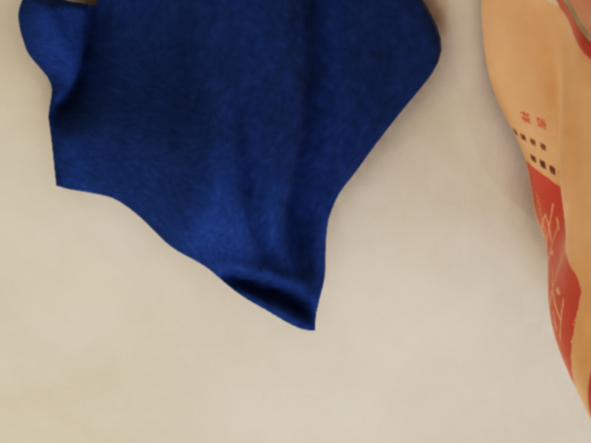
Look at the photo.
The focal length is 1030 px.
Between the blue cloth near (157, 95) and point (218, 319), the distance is 135 mm.
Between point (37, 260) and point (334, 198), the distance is 141 mm.
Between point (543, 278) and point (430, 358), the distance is 66 mm.
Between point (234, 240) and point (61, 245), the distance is 101 mm.
